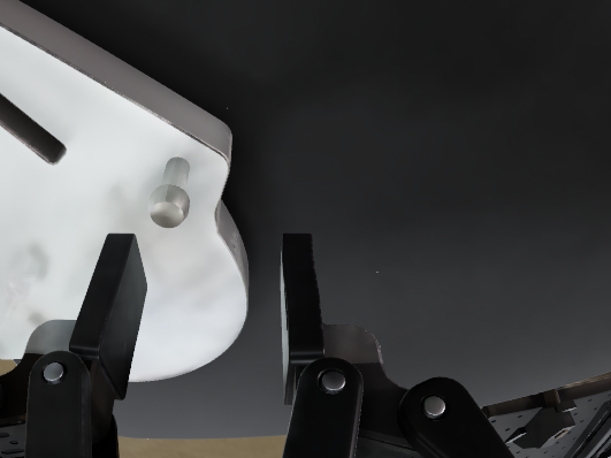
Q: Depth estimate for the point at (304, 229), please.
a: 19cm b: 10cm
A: a
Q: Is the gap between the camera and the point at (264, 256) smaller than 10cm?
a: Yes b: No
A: b
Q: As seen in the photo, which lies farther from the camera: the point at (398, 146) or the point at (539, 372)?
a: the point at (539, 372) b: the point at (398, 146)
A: a
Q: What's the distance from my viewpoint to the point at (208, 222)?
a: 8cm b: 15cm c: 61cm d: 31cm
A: b
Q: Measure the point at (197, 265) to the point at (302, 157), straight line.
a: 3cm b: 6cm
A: b
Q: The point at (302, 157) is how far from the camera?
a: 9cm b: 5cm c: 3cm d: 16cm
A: d
